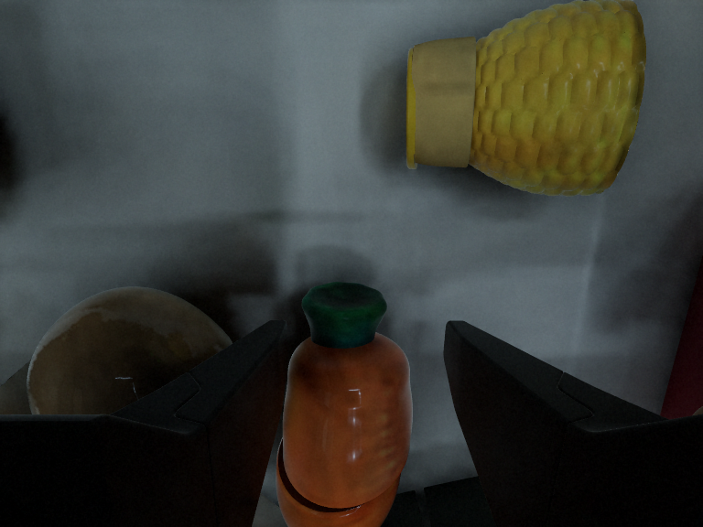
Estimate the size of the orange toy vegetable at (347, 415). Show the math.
Real size ≈ 5.4 cm
Endpoints: (347, 282), (347, 507)
Size in the image = 507 - 282 = 225 px
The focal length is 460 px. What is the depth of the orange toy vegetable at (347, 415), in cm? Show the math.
Depth = focal length * real size / size in the image = 460 * 5.4 / 225 = 11.0 cm
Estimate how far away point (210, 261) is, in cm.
12.5
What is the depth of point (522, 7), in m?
0.107
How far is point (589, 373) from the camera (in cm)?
14.2
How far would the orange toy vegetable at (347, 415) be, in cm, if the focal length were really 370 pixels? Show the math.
Depth = focal length * real size / size in the image = 370 * 5.4 / 225 = 8.9 cm
